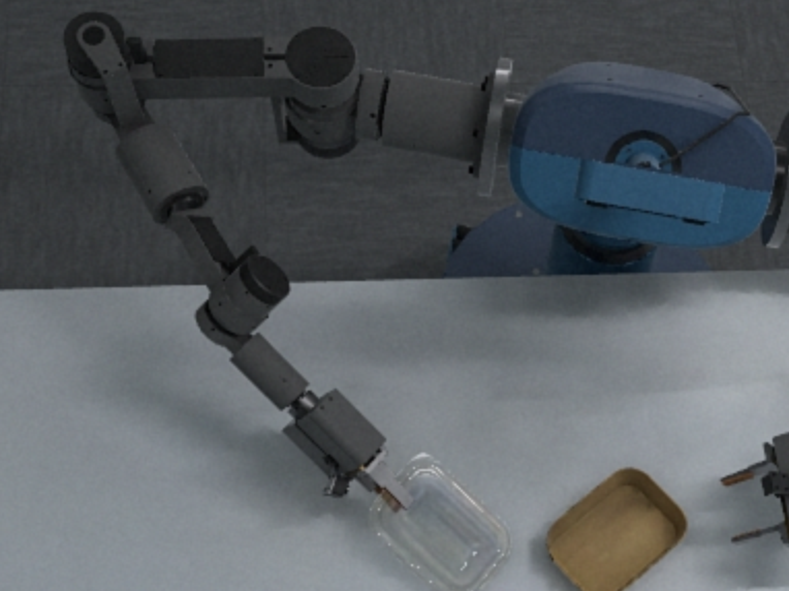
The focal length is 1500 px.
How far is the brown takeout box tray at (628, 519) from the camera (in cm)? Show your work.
Physical size ≈ 16.1 cm
Opposite edges: (566, 576), (664, 490)
Size in the image = √((664 - 566)² + (576 - 490)²) = 130 px
Distance = focal length · physical size / size in the image = 1500 · 16.1 / 130 = 185.8 cm
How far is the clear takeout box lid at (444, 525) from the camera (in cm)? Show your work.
Physical size ≈ 12.5 cm
Opposite edges: (408, 567), (475, 492)
Size in the image = √((475 - 408)² + (567 - 492)²) = 101 px
Distance = focal length · physical size / size in the image = 1500 · 12.5 / 101 = 185.6 cm
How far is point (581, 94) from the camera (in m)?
1.714
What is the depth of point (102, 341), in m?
1.887
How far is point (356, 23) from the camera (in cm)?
312.7
